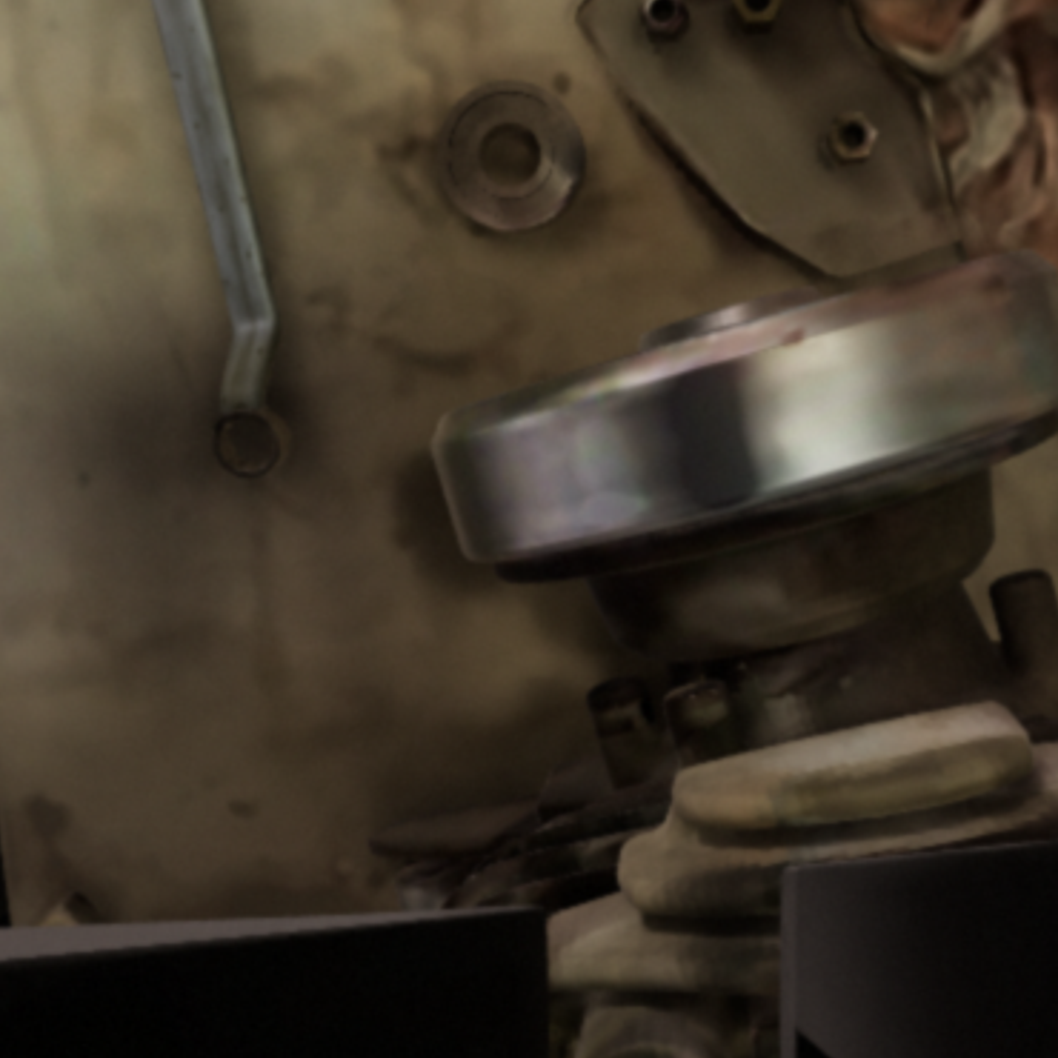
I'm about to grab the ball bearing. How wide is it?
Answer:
Just about 3.5 cm.
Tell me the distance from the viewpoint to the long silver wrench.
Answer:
31.8 cm, roughly.
